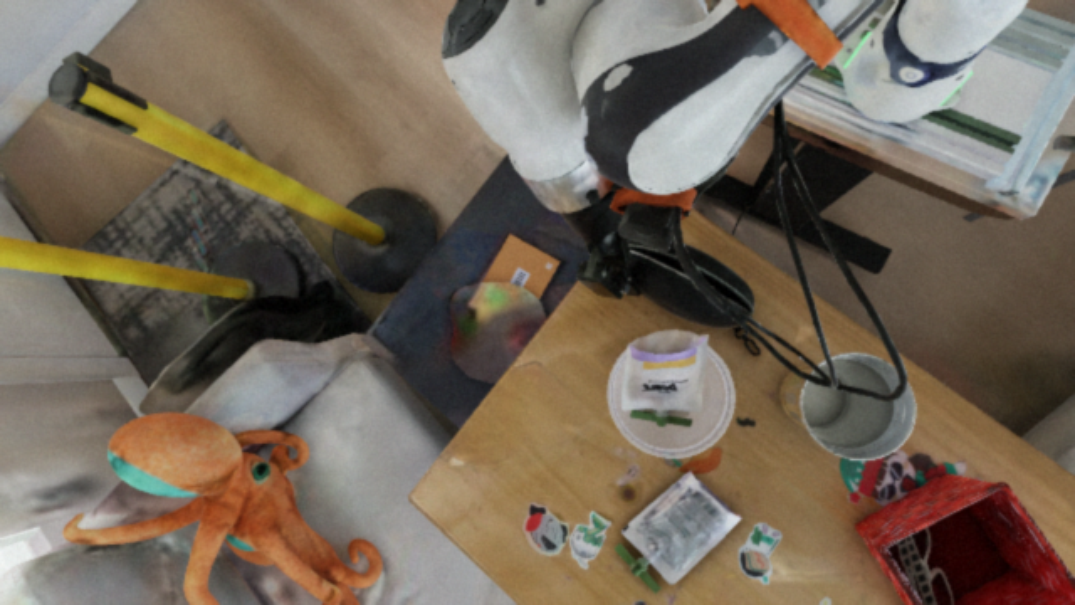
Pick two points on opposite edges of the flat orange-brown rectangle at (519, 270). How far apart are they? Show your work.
Actual span ≈ 13.7 cm
Opposite edges: (495, 257), (546, 285)
Span in pixels = sqrt((546 - 495)^2 + (285 - 257)^2) = 58 px
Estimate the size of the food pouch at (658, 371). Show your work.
Actual span ≈ 7.4 cm
Opposite edges: (625, 368), (703, 376)
Span in pixels = sqrt((703 - 625)^2 + (376 - 368)^2) = 78 px
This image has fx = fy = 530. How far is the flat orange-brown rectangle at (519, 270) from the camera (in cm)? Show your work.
Depth = focal length * actual span / span in pixels = 530 * 13.7 / 58 = 125.2 cm
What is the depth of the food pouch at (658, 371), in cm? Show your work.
Depth = focal length * actual span / span in pixels = 530 * 7.4 / 78 = 50.3 cm
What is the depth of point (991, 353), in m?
1.40
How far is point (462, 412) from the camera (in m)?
1.22
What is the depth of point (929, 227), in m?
1.46
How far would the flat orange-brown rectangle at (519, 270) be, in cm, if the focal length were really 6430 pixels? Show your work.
Depth = focal length * actual span / span in pixels = 6430 * 13.7 / 58 = 1518.8 cm
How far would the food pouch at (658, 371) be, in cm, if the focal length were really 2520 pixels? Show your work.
Depth = focal length * actual span / span in pixels = 2520 * 7.4 / 78 = 239.1 cm
